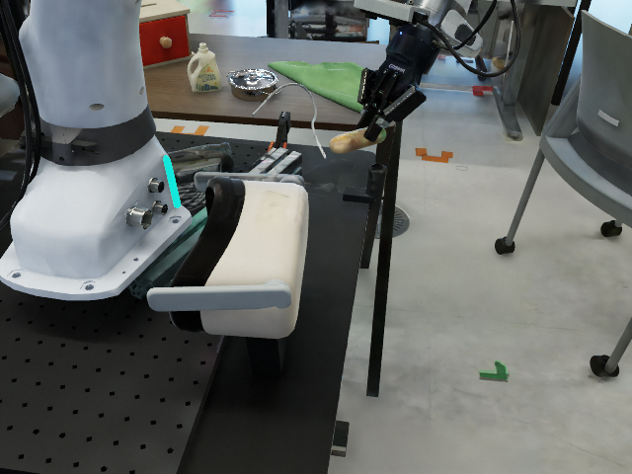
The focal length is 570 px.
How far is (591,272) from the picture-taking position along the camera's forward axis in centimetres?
182.1

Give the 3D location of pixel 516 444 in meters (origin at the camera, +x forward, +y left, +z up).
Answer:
(1.330, -0.471, -0.487)

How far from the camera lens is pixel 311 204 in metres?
0.836

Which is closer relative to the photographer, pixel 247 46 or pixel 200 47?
pixel 200 47

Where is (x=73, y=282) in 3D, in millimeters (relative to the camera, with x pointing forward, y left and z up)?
(572, 244, -46)

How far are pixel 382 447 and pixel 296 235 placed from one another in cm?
96.1

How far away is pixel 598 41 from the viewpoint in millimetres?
1324

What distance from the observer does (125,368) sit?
57.3 centimetres

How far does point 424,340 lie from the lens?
157.9cm

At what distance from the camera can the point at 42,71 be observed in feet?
1.737

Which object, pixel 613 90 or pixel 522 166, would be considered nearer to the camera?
pixel 613 90

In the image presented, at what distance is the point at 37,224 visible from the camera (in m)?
0.557

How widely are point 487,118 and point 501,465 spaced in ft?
5.920

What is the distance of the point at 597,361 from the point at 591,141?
56.6 cm

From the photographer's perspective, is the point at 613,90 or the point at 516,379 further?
the point at 516,379

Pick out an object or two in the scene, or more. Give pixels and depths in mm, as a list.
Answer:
- toy loaf [344, 144]: 866 mm
- cream detergent bottle [208, 70]: 1123 mm
- silver pot lid [254, 76]: 1124 mm

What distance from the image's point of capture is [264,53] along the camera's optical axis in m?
1.335

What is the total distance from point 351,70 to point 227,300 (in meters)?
0.866
